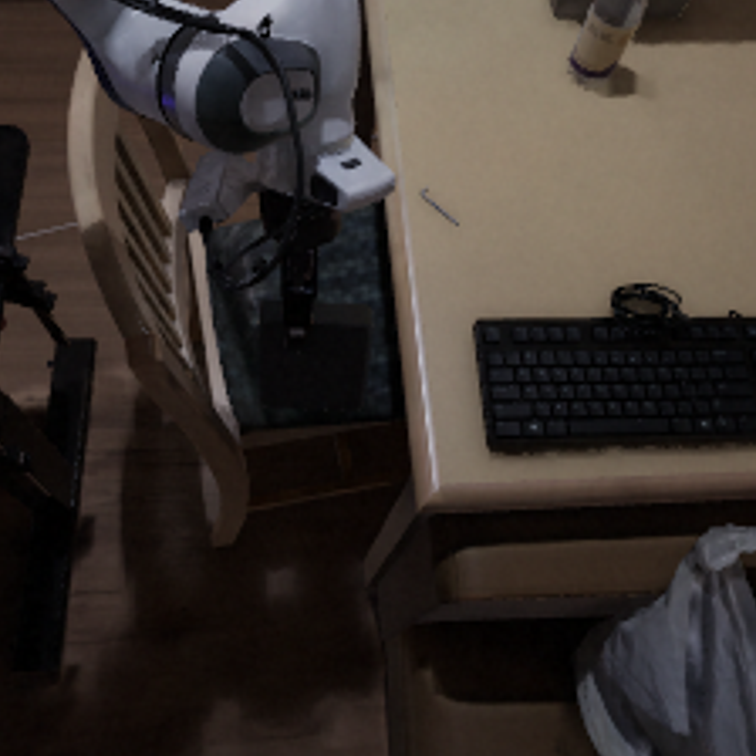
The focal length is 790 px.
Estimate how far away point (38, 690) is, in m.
1.367
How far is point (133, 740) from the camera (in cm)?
134.5
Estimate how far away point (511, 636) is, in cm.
102.7
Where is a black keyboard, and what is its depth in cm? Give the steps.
Position in the image: (595, 376)
Opposite edges: (686, 313), (690, 445)
Apparent span = √((690 − 686)² + (445 − 313)²) = 132 px
True span ≈ 14.1 cm
Depth = focal length × true span ÷ apparent span = 790 × 14.1 ÷ 132 = 84.4 cm
